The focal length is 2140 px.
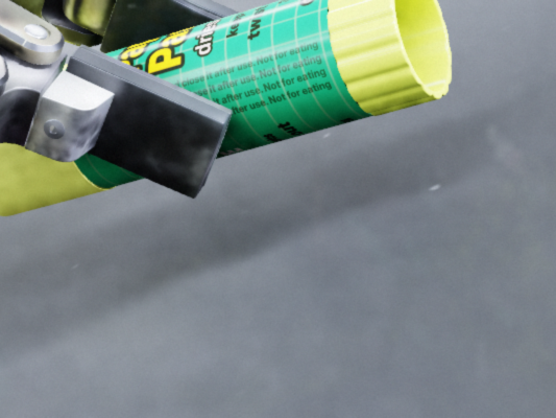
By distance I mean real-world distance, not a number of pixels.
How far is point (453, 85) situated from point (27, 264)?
0.382ft

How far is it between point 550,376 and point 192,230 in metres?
0.149

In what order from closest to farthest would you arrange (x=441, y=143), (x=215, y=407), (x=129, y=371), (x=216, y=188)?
(x=215, y=407)
(x=129, y=371)
(x=441, y=143)
(x=216, y=188)

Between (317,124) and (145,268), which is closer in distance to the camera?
(317,124)

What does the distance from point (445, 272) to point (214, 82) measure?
0.067 m

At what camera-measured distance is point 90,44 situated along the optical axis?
0.504m

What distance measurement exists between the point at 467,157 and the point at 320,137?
0.058 meters

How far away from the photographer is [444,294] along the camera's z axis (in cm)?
43.2

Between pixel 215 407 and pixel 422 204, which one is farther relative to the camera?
pixel 422 204

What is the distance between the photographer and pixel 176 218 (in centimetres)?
52.6

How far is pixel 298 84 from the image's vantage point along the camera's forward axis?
45.5 cm

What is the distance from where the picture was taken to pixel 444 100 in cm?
51.7

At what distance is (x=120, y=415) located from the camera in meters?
0.447

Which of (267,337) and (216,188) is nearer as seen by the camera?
(267,337)

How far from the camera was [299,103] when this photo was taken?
0.458 metres

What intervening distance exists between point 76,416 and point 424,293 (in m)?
0.080

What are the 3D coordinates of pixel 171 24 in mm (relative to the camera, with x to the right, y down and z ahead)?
(-24, -42, 492)

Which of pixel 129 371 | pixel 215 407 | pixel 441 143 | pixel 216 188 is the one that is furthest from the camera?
pixel 216 188

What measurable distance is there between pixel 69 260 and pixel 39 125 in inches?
3.30

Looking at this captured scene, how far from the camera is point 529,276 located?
423mm

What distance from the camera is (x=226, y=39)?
0.464 m

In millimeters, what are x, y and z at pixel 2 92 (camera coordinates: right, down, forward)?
(-57, -24, 441)

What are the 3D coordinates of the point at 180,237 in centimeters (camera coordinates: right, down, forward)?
(-2.3, 0.7, 51.5)
